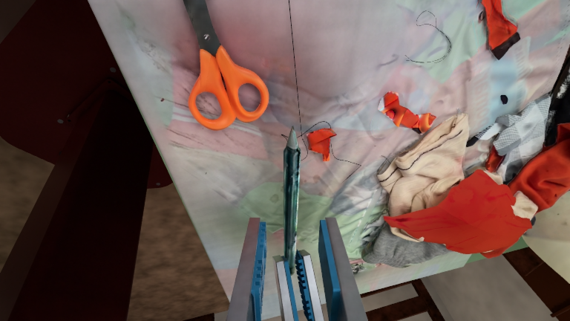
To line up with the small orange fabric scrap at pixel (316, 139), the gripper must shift right.
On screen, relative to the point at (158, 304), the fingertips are higher.
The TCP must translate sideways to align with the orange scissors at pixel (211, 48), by 56 millimetres to the left.
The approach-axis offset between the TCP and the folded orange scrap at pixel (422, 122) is 167 millimetres.
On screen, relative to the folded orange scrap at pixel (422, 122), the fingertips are lower.
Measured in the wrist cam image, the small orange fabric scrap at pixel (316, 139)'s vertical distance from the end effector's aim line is 5 millimetres up.
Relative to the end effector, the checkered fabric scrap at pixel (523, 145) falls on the right.
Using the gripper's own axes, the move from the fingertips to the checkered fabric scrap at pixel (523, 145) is 308 millimetres to the right, 32 millimetres down and 214 millimetres forward.
